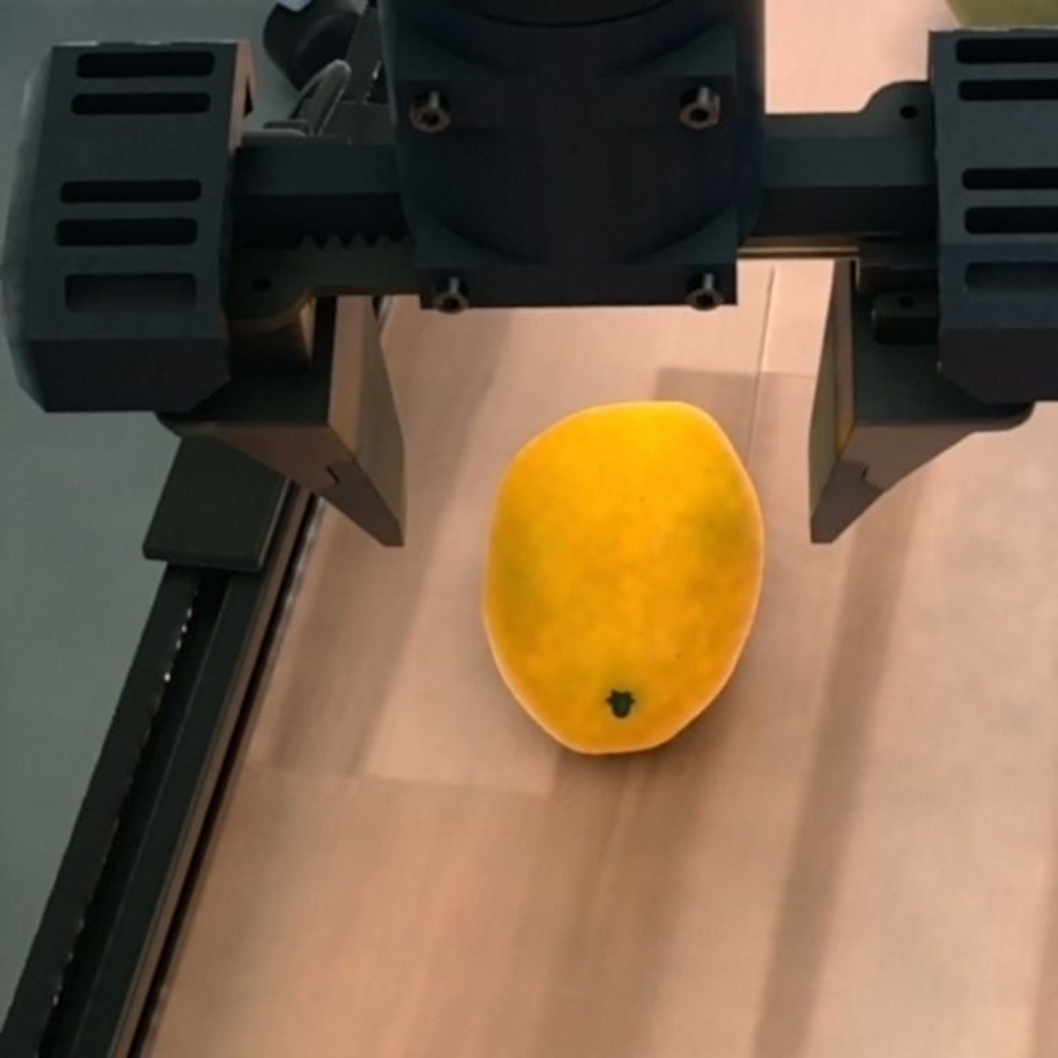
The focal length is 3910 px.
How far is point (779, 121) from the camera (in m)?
0.620
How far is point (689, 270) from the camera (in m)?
0.582
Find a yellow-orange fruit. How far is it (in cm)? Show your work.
Pixel: (608, 517)
Edges: (622, 403), (622, 751)
Apparent span = 751 - 403 = 348 px
True span ≈ 6.2 cm
Depth = focal length * true span / apparent span = 3910 * 6.2 / 348 = 69.7 cm
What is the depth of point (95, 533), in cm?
192.9
